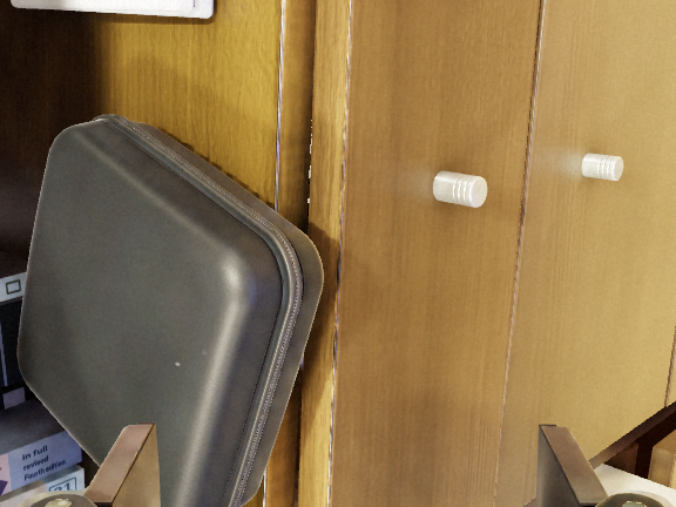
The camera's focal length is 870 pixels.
How far must the arm move sideways so the gripper is aligned with the black case located at (107, 337) (metres)? -> 0.081 to the left
How far must the arm move sideways so the gripper is aligned with the spot at (475, 412) (metres)? -> 0.057 to the right
How far must the arm move sideways so the gripper is aligned with the spot at (609, 269) (metres)? -> 0.142 to the right
How much further along its pointing direction must the tool tip go to reach the level of the black case located at (107, 337) (metres)? Digits only. -> 0.088
What is the depth gap between the gripper fingertips and the spot at (475, 412), along the approach direction only (metres)? Digits only. -> 0.173
What's the range from the camera to the spot at (609, 269) (metres)? Digits only. -> 0.475
